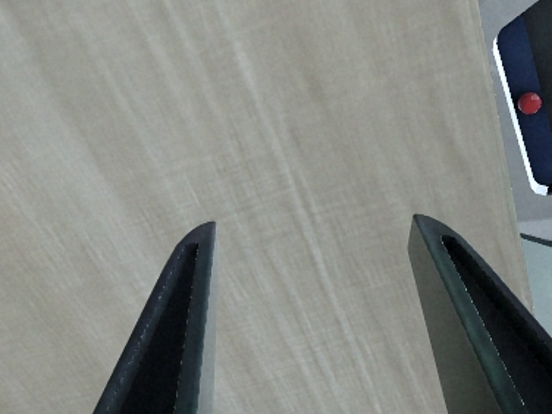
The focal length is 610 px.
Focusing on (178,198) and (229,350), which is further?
(229,350)

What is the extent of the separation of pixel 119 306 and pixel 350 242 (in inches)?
3.46

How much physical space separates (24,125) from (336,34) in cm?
9.7

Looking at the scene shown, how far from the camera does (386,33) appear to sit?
0.562ft

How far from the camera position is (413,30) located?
0.562 feet

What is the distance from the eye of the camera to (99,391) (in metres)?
0.253

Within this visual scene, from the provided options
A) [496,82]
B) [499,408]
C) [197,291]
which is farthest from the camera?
[496,82]

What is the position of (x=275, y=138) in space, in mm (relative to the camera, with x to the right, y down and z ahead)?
(0, -21, 189)

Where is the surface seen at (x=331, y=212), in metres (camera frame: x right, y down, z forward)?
(0.018, 0.002, 0.205)

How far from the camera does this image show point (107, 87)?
0.177 metres

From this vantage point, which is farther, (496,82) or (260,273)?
(496,82)

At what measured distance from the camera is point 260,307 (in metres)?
0.229

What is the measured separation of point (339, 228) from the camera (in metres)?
0.209

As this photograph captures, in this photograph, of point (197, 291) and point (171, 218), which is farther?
point (171, 218)

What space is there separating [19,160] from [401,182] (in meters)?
0.122

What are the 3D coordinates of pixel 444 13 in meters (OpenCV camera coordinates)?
(0.045, -0.052, 0.169)

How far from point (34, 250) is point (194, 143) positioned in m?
0.072

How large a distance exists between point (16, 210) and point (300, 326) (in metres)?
0.111

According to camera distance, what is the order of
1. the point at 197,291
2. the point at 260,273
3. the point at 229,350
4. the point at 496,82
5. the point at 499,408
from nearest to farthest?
the point at 499,408
the point at 197,291
the point at 260,273
the point at 229,350
the point at 496,82

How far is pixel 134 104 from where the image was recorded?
0.180m

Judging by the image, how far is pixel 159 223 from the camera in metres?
0.205

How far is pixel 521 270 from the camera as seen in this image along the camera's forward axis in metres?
0.223

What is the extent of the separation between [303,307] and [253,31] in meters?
0.106
